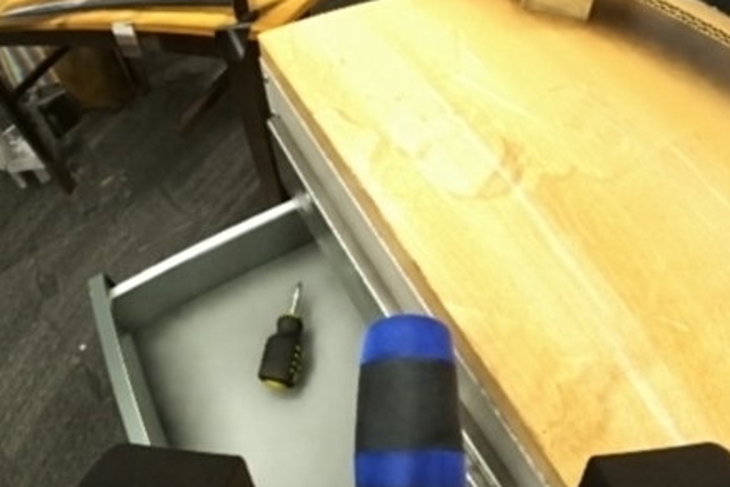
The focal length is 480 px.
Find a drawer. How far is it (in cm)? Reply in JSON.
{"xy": [332, 227], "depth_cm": 29.1}
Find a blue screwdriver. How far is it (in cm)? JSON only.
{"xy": [399, 396], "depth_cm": 13.8}
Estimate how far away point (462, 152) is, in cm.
25.0
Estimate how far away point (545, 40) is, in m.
0.315
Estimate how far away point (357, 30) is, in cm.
30.4
